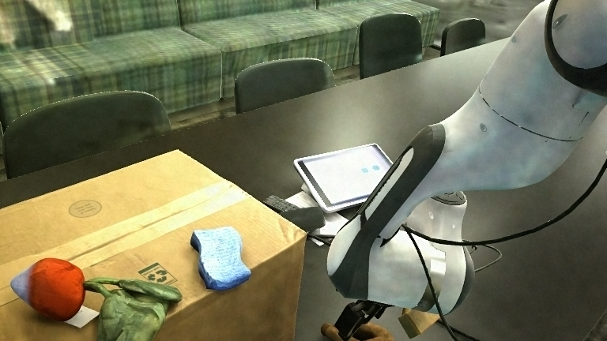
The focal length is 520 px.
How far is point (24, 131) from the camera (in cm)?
142.6
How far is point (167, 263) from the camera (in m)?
0.737
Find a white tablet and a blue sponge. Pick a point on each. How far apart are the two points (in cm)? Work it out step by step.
White tablet: at (332, 187), depth ≈ 134.6 cm
Blue sponge: at (213, 245), depth ≈ 74.4 cm
Offset across the image ≈ 21.6 cm
Depth offset = 134.6 - 74.4 = 60.2 cm
Distance = √(offset across the image² + depth offset²) = √(21.6² + 60.2²) = 64.0 cm
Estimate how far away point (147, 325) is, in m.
0.591
